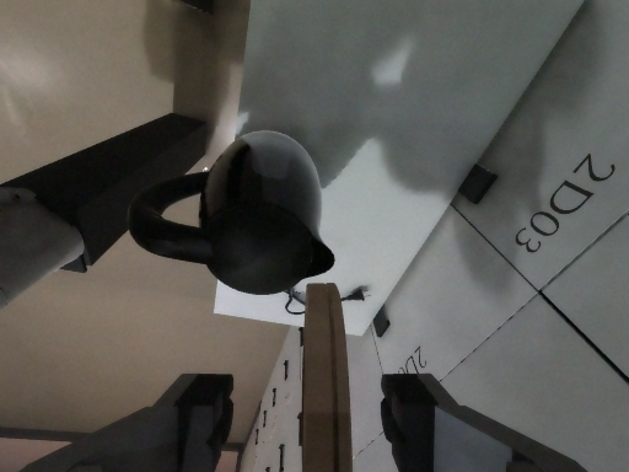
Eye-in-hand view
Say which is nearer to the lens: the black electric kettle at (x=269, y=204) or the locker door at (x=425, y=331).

The black electric kettle

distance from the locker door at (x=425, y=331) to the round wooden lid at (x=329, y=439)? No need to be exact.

45 cm

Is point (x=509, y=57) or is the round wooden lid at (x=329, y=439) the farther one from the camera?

Point (x=509, y=57)

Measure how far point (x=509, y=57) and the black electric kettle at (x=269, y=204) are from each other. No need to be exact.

39 cm

